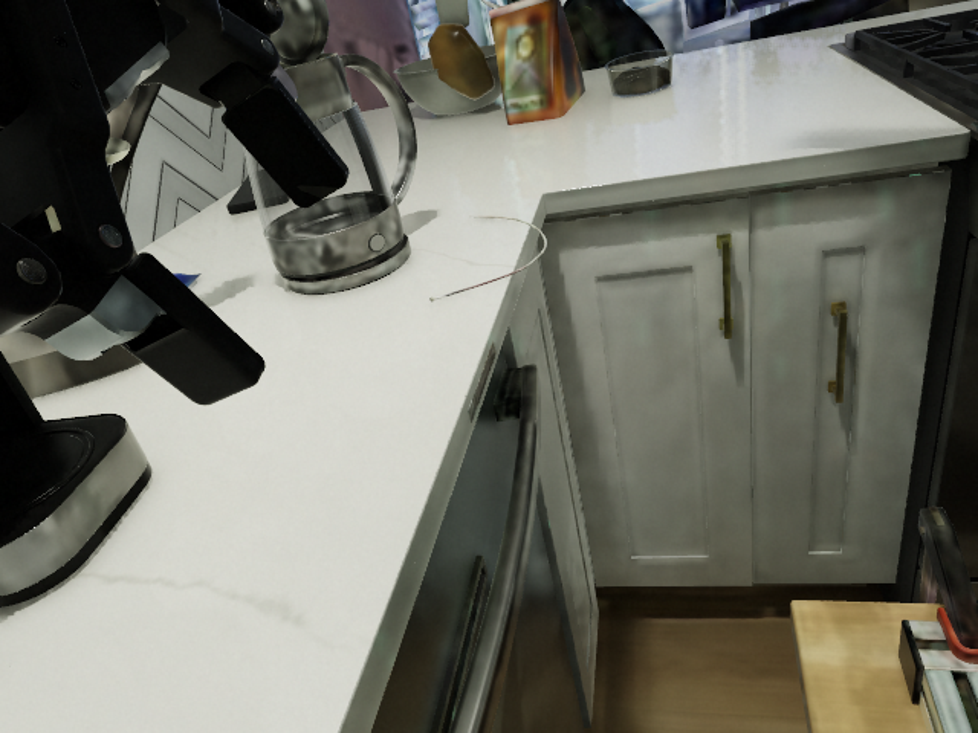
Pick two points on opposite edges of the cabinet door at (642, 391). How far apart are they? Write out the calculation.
Physical span ~ 28.7 cm
Edge pixels: (562, 393), (750, 389)
Apparent span = sqrt((750 - 562)**2 + (393 - 389)**2) = 188 px
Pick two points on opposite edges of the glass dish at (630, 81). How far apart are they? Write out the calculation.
Physical span ~ 12.1 cm
Edge pixels: (608, 80), (672, 67)
Apparent span = sqrt((672 - 608)**2 + (80 - 67)**2) = 65 px
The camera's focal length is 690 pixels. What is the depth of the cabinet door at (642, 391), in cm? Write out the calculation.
Distance from the camera = focal length * physical span / apparent span = 690 * 28.7 / 188 = 105.3 cm
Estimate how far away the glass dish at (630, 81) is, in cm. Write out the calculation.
Distance from the camera = focal length * physical span / apparent span = 690 * 12.1 / 65 = 128.4 cm
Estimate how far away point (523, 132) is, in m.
1.27
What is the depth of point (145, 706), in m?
0.34
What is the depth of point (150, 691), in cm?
34.8
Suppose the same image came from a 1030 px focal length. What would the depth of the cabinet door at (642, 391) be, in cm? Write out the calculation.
Distance from the camera = focal length * physical span / apparent span = 1030 * 28.7 / 188 = 157.2 cm
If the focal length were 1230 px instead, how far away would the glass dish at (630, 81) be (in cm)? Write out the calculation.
Distance from the camera = focal length * physical span / apparent span = 1230 * 12.1 / 65 = 229.0 cm
